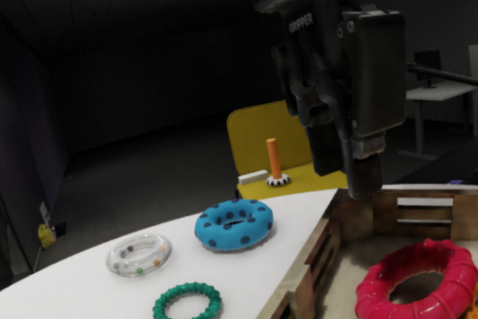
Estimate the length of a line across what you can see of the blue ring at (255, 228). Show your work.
Real size ≈ 9.4 cm
Edge pixels: (195, 234), (272, 215)
Apparent size = sqrt((272 - 195)^2 + (234 - 215)^2) = 79 px
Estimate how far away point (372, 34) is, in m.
0.132
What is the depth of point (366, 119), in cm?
15.0
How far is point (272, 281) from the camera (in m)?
0.296
